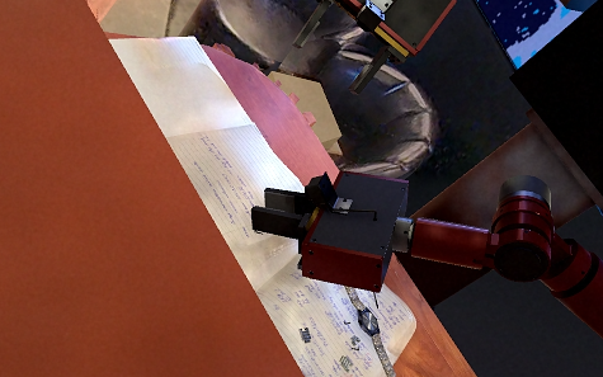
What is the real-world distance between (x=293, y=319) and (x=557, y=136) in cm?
46.0

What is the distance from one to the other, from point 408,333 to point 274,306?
0.213 meters

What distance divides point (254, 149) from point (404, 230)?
9.78 inches

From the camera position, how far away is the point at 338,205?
0.662 meters

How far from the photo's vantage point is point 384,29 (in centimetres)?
71.2

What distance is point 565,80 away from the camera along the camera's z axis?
2.705ft

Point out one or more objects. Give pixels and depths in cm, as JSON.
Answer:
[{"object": "silver watch", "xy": [372, 326], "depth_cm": 73.8}]

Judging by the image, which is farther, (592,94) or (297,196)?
(592,94)

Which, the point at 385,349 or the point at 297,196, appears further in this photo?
the point at 385,349

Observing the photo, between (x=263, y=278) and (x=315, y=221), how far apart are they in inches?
3.74

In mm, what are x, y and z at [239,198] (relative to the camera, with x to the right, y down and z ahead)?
(-73, 12, 717)

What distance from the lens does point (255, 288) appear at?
0.664 metres

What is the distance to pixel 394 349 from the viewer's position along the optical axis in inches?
29.61

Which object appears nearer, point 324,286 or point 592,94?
point 324,286

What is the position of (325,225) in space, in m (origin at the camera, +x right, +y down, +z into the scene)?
(0.025, 0.038, 0.635)

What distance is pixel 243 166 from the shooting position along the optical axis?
75.8cm

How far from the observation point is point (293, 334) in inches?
25.52

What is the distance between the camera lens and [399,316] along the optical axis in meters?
0.782
